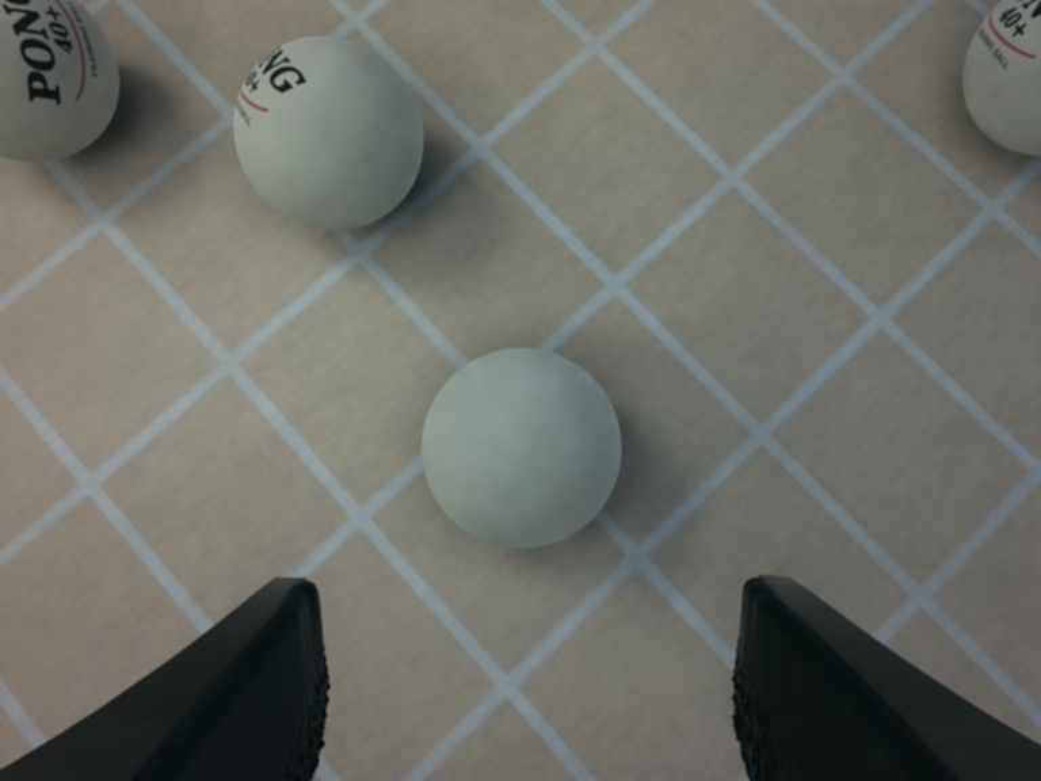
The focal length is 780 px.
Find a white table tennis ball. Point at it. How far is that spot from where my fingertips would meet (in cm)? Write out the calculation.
Where the fingertips would meet: pixel (533, 634), depth ≈ 10.6 cm
White table tennis ball: pixel (343, 163), depth ≈ 15.4 cm
Ahead = object depth - fingertip depth = 15.4 - 10.6 = 4.8 cm
Right of the fingertips ≈ -3.7 cm
Down from the fingertips ≈ -7.8 cm
Distance = √(ahead² + right² + down²) = √(4.8² + (-3.7)² + (-7.8)²) = 9.9 cm
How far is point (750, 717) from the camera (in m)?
0.098
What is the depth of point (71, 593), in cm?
17.0
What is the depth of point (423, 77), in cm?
19.6
